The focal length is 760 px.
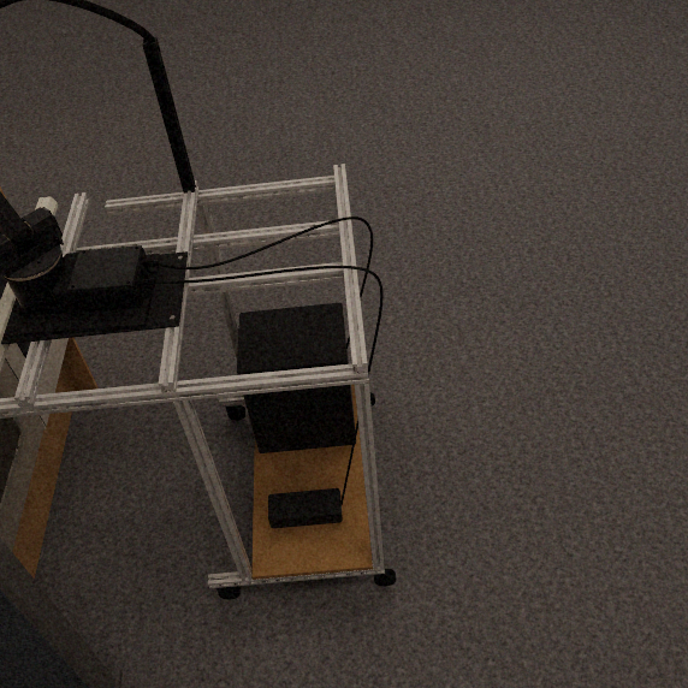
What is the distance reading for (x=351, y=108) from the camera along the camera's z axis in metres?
2.683

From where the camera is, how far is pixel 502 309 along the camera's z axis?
6.392 feet

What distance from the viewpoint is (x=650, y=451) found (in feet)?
5.330

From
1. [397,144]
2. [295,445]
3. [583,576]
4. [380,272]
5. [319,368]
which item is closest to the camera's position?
[319,368]

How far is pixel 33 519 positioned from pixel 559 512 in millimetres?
1073

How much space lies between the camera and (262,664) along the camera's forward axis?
1371 mm

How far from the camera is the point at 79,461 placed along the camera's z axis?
1720mm

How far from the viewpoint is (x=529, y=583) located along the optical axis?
1.441 m

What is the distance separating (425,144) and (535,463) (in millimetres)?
1253

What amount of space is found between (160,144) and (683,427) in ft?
6.160

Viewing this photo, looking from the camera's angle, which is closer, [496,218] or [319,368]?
[319,368]

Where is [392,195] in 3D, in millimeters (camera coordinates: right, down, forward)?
(145, -446, 2318)

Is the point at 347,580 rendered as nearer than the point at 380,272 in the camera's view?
Yes

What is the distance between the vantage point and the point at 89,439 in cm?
176.1

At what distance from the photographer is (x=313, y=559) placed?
1.412 metres

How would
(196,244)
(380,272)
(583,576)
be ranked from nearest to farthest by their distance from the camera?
(196,244)
(583,576)
(380,272)

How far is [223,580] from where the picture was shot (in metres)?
1.409

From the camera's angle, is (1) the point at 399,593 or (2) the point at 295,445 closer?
(1) the point at 399,593

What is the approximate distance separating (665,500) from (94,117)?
230.5 centimetres

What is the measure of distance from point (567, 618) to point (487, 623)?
0.469 ft

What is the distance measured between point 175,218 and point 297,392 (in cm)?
108.7

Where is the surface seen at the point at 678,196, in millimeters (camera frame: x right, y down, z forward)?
(944, -415, 2203)

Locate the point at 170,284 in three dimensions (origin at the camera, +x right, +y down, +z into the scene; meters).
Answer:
(-0.257, -0.088, 1.126)
